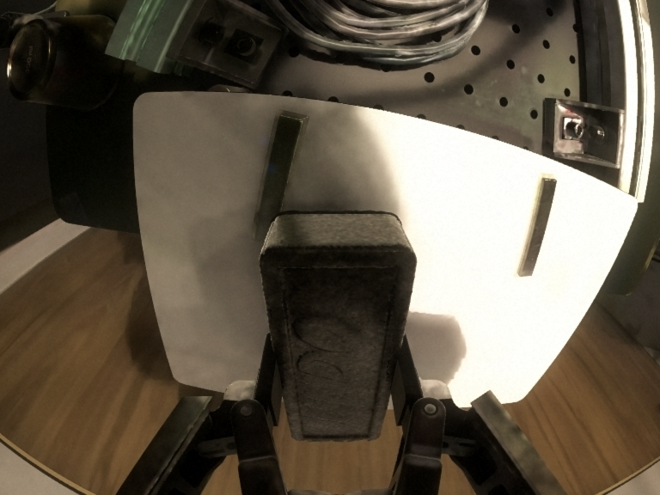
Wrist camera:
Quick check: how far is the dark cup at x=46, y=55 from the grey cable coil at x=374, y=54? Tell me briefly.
Around 6.9 inches.

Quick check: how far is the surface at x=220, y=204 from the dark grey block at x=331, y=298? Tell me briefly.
Around 2.8 inches.

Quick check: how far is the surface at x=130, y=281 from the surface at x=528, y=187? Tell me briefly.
Around 24.8 inches.

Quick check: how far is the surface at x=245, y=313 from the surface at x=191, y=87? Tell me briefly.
Around 5.3 inches.

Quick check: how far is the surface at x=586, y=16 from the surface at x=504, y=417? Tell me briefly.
Around 9.6 inches.

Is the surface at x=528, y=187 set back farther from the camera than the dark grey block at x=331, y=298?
yes

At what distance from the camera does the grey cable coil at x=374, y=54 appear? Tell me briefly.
The camera is 5.3 inches from the grey cable coil at x=374, y=54.

